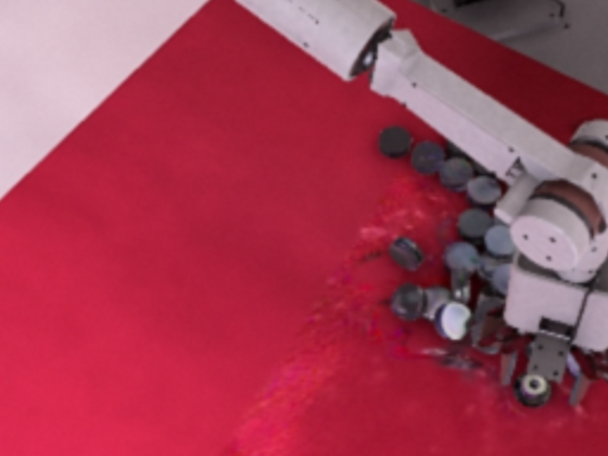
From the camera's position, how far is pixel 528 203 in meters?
0.68

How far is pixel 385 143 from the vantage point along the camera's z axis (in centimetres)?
112.9

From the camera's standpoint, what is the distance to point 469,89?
2.268 ft

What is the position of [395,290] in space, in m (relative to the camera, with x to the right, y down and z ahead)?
(0.085, 0.058, 1.036)

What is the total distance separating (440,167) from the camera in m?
1.11

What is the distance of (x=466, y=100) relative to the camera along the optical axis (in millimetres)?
688

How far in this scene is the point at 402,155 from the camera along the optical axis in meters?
1.13

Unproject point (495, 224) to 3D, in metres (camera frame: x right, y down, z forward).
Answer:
(0.184, -0.004, 1.070)

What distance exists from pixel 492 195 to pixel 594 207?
415 mm

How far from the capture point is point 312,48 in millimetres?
707

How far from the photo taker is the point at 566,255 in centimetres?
66.8

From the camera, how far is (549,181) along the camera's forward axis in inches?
26.97

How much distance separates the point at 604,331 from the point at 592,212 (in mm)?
192

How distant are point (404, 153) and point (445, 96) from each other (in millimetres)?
442

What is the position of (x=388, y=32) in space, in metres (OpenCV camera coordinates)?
(0.054, -0.125, 0.706)

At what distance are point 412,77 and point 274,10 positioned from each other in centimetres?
9.8
